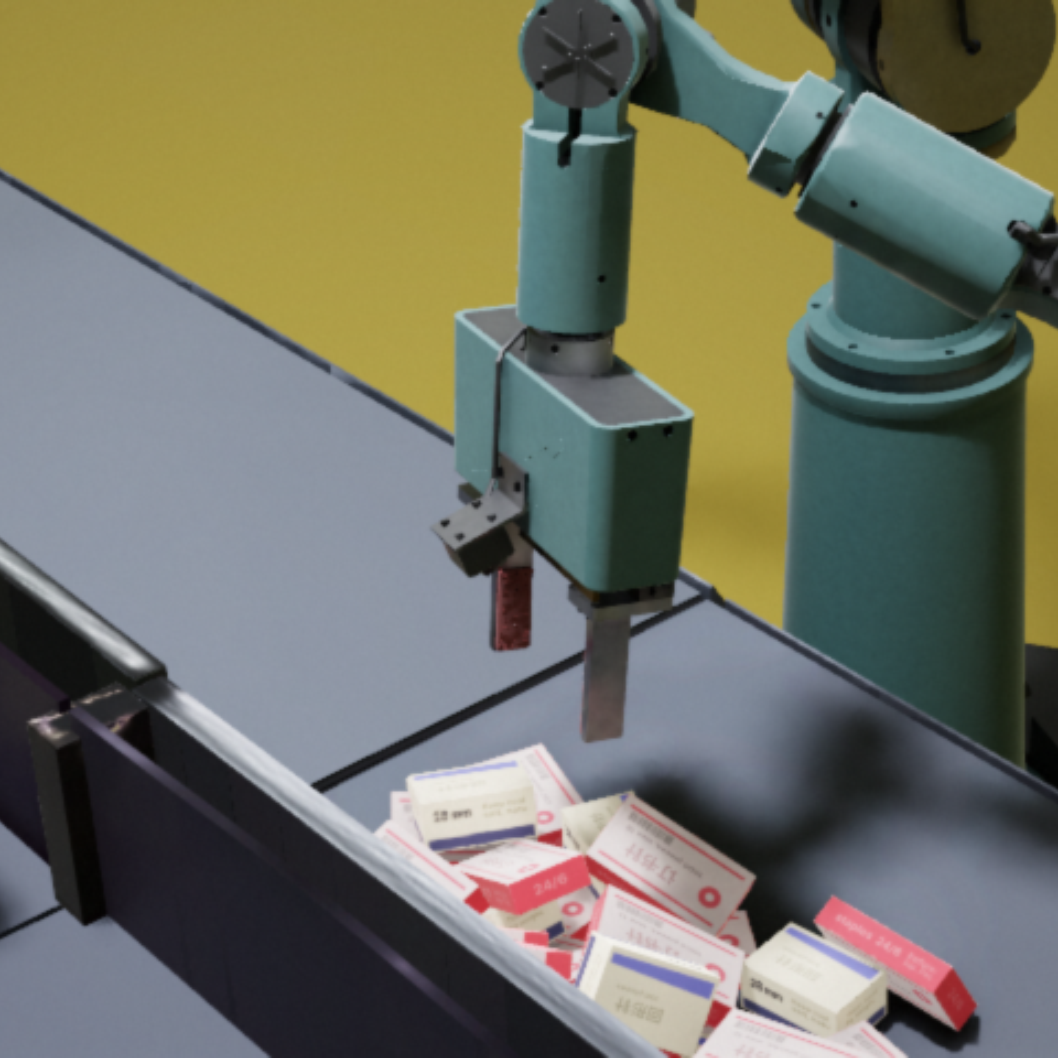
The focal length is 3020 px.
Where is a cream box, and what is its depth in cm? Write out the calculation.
Position in the image: (479, 814)
Endpoints: (412, 816), (533, 796)
Size in pixels = sqrt((533 - 412)**2 + (816 - 796)**2) = 123 px
Real size ~ 5.7 cm
Depth = focal length * real size / size in pixels = 3020 * 5.7 / 123 = 140.0 cm
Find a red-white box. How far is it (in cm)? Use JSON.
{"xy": [532, 880], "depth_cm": 131.6}
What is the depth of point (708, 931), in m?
1.340
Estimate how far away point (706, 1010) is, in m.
1.271
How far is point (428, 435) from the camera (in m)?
1.795
